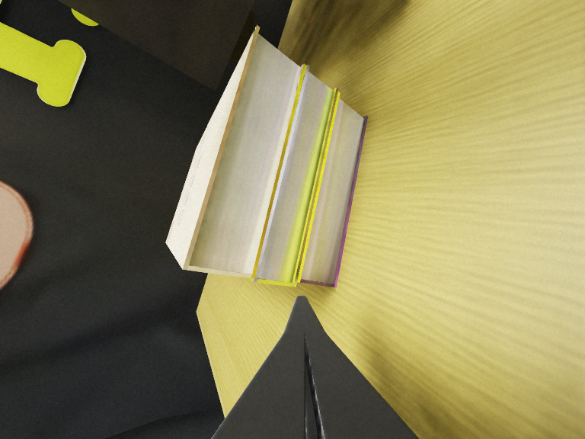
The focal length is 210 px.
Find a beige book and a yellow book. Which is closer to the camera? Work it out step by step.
Beige book: at (241, 121), depth: about 14.3 cm
Yellow book: at (300, 165), depth: about 16.7 cm
Compare the depths: 14.3 < 16.7
Closer to the camera: beige book
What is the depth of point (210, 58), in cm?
31.7
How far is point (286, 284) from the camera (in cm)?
15.5
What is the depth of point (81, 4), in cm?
28.2
